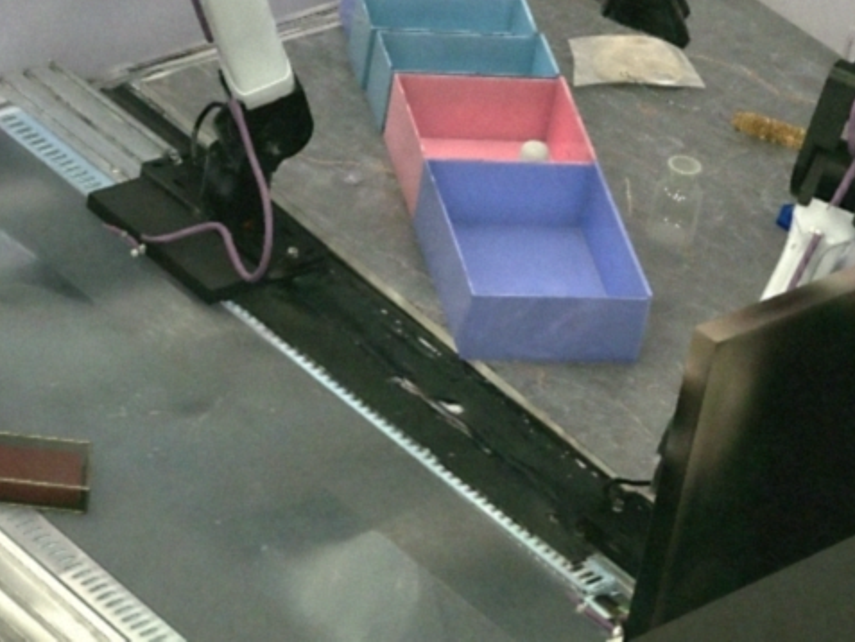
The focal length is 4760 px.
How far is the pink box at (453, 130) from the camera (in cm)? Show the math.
Actual span ≈ 18.4 cm
Endpoints: (388, 151), (571, 94)
Span in the image = √((571 - 388)² + (151 - 94)²) = 192 px
Distance from the camera = focal length × actual span / span in the image = 4760 × 18.4 / 192 = 456.2 cm
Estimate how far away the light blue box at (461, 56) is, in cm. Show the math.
Actual span ≈ 16.5 cm
Endpoints: (367, 85), (528, 37)
Span in the image = √((528 - 367)² + (85 - 37)²) = 168 px
Distance from the camera = focal length × actual span / span in the image = 4760 × 16.5 / 168 = 467.5 cm
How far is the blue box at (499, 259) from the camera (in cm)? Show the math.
Actual span ≈ 20.5 cm
Endpoints: (424, 258), (639, 263)
Span in the image = √((639 - 424)² + (263 - 258)²) = 215 px
Distance from the camera = focal length × actual span / span in the image = 4760 × 20.5 / 215 = 453.9 cm
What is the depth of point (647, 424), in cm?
422.3
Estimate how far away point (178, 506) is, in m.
3.994
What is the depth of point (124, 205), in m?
4.346
